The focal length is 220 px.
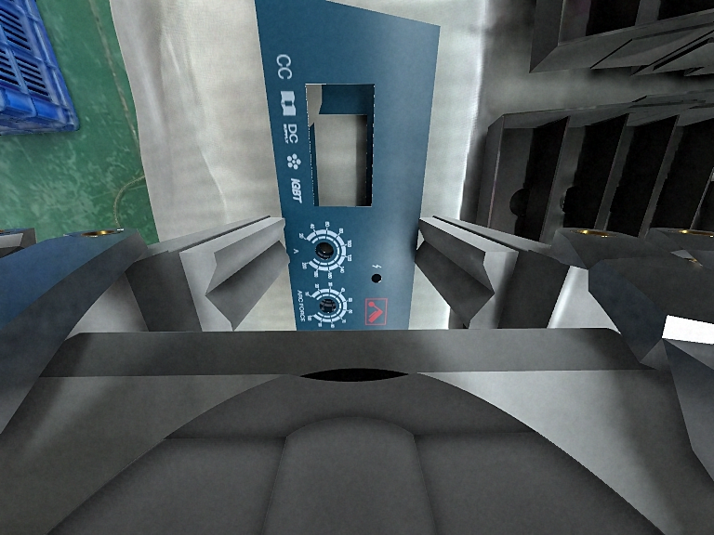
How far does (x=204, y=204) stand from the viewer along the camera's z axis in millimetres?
129

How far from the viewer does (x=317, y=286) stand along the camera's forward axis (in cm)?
11.0

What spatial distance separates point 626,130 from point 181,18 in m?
0.21

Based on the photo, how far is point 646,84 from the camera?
11.7 cm

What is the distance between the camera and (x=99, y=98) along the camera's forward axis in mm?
733

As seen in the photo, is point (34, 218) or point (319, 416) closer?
point (319, 416)

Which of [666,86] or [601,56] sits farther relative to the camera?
[666,86]

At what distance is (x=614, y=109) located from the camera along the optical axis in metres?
0.09

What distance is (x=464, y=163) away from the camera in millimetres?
116

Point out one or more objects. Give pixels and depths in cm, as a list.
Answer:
- blue faceplate (372, 240): 10.1 cm
- blue plastic crate (15, 108): 61.5 cm

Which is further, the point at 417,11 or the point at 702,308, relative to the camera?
the point at 417,11

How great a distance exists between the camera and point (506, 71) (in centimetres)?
10.5

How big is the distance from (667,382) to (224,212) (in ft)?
0.50

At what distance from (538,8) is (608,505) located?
0.14 metres

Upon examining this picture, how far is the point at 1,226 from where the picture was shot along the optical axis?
83.3cm

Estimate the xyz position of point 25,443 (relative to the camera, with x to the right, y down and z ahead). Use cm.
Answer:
(-1.7, 0.9, 1.1)

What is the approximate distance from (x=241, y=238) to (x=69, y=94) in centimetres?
128.0

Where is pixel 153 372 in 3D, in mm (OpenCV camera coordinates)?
(-15, 8, 16)
